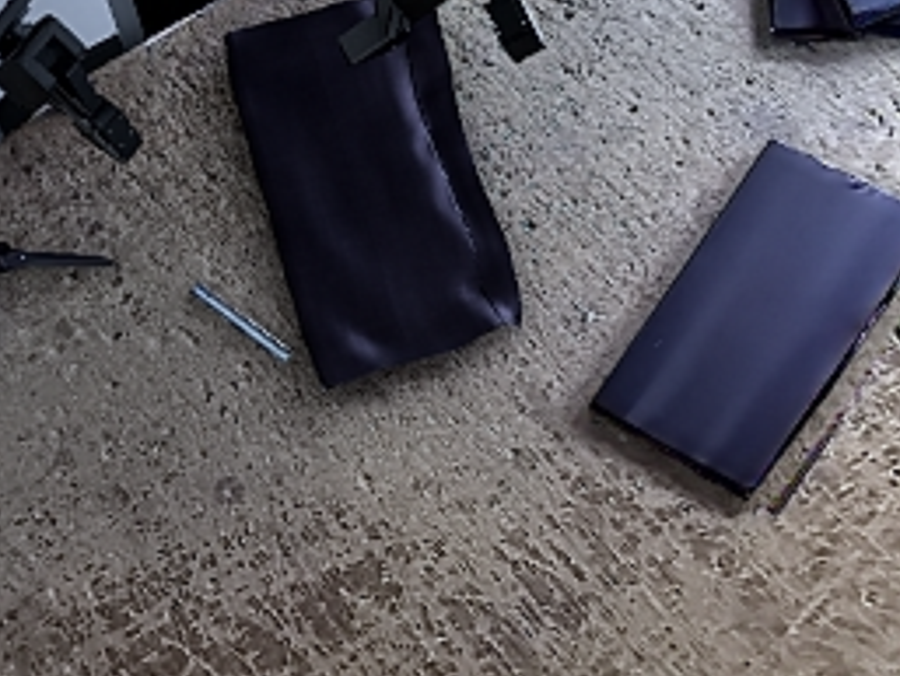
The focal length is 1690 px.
> need width of the dark rectangular slab seen at 730,334
(in feet)
I'd estimate 0.6 feet.
> Please report the distance between the lens and the dark rectangular slab seen at 730,334. (in feet)
The camera is 4.9 feet from the dark rectangular slab seen at 730,334.
